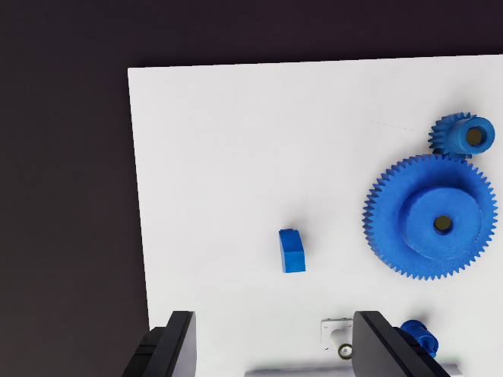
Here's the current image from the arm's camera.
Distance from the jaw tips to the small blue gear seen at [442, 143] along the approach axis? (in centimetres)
About 6.2 cm.
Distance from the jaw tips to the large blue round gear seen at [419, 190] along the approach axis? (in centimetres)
About 5.9 cm.
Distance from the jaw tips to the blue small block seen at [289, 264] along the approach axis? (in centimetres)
About 4.6 cm.
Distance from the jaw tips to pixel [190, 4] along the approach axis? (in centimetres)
About 7.6 cm.
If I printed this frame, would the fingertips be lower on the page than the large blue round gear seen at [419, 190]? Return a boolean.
True.
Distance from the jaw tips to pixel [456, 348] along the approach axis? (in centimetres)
About 7.2 cm.
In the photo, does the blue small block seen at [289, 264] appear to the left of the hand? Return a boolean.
false
